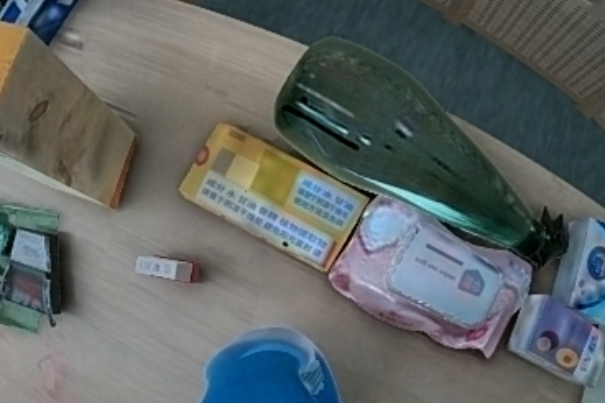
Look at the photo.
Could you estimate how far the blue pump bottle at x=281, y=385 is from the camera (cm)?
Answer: 14.7 centimeters
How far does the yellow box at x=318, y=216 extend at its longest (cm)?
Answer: 14.6 centimeters
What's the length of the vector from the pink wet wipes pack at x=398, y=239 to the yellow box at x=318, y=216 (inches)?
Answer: 2.7 inches
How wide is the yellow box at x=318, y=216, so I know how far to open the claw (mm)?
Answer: 73 millimeters
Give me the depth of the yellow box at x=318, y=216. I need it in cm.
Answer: 36.6 centimeters
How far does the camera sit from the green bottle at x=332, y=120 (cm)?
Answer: 29.8 centimeters
